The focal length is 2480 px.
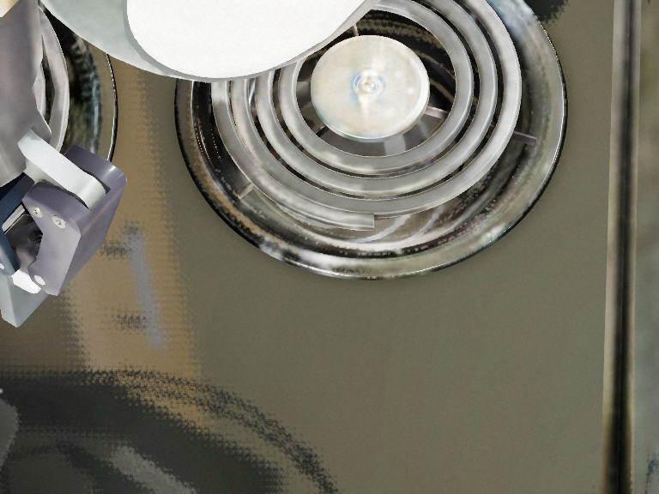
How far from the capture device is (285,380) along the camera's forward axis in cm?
113.3

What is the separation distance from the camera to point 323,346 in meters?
1.139

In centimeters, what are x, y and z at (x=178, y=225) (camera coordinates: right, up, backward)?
(-7.1, 1.0, -116.8)

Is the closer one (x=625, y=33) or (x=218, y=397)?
(x=218, y=397)

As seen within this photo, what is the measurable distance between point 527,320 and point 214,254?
150 mm

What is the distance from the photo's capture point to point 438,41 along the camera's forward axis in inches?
48.55

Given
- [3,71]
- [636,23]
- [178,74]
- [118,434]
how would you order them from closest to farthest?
[178,74] → [3,71] → [118,434] → [636,23]

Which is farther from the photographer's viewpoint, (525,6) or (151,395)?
(525,6)

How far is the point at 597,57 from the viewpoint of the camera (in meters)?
1.201

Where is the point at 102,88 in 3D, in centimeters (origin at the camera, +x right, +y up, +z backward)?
(-11.0, 7.7, -119.9)

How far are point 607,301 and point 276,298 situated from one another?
0.153 metres

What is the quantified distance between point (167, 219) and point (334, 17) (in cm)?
52.9

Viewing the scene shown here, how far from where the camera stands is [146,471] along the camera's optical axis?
1116 mm

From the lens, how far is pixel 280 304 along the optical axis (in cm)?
114.9

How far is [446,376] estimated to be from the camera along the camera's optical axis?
3.711ft

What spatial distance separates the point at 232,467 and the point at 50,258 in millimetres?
291

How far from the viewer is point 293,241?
1164 millimetres
